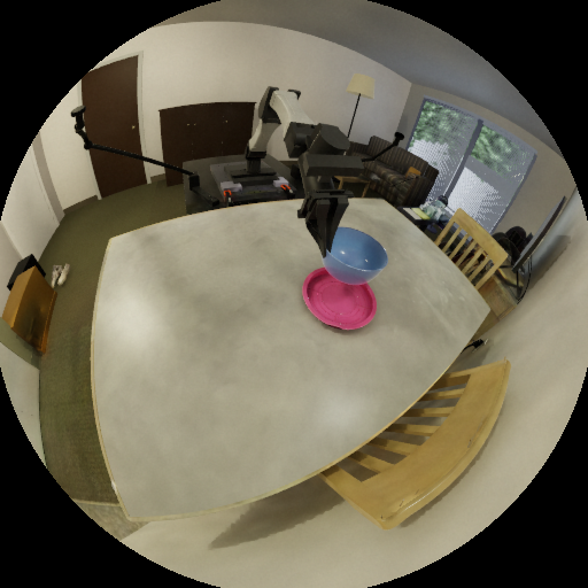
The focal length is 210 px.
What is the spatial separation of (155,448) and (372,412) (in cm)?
38.0

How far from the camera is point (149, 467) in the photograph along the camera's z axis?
192 millimetres

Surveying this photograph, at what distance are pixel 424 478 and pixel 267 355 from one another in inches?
12.81

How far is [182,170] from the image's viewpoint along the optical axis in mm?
660

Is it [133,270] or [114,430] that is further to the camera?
[133,270]

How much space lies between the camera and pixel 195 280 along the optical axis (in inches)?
17.17

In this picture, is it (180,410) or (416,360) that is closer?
(180,410)

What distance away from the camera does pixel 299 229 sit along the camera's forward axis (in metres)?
0.617

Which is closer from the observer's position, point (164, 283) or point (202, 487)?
point (202, 487)

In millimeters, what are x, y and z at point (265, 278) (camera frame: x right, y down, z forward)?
(-64, -35, 472)

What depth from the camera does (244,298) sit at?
43.0cm

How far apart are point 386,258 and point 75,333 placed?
1871 mm

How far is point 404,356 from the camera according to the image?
1.307 ft

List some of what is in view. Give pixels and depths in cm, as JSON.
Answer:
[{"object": "wooden chair", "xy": [414, 478], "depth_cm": 16.6}, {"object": "blue bowl", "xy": [350, 246], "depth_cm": 48.4}]

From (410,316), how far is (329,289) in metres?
0.225

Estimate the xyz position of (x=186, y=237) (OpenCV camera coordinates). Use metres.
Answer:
(-0.304, -0.161, 0.523)

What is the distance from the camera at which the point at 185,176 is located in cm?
85.2

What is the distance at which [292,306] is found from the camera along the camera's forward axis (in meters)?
0.437
